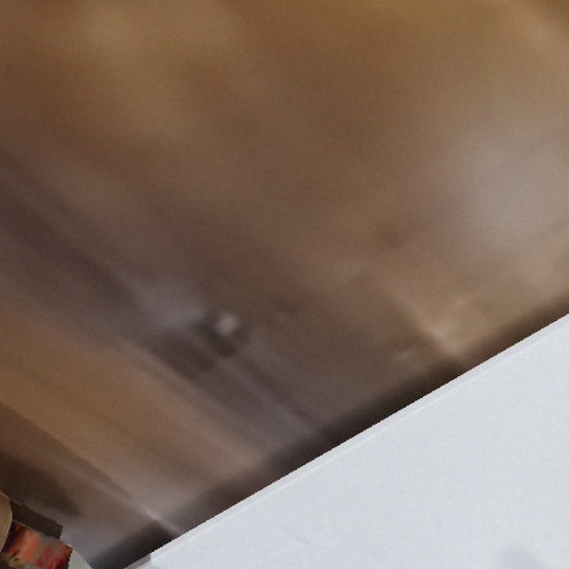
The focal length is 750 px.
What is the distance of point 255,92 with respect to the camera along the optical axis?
0.533 ft

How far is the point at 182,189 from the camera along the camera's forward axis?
178 millimetres

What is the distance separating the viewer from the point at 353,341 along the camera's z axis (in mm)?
207

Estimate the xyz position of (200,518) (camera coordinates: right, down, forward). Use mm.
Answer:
(-29, 82, 260)

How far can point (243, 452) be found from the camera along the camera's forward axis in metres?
0.237

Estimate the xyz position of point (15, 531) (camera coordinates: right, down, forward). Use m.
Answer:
(-0.080, 0.074, 0.225)

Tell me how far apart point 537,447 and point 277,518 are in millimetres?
87

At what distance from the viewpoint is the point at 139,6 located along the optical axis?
0.500ft

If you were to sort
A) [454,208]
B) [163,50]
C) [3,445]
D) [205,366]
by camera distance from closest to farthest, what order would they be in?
1. [163,50]
2. [454,208]
3. [205,366]
4. [3,445]

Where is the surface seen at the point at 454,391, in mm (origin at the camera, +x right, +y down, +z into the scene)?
(48, 30, 207)

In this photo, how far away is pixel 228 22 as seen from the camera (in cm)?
15.4

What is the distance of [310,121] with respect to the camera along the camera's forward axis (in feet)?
0.546

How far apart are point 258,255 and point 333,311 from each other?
0.088 ft

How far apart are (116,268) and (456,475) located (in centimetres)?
12.2

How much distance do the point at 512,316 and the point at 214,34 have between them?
10.6 cm

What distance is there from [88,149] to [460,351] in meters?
0.111

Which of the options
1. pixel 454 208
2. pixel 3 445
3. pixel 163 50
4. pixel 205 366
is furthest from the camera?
pixel 3 445

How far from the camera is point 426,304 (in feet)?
0.650

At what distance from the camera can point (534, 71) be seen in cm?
15.8

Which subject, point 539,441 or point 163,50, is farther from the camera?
point 539,441

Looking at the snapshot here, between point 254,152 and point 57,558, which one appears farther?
point 57,558

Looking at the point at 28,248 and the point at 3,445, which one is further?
the point at 3,445

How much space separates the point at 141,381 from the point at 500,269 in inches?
4.16
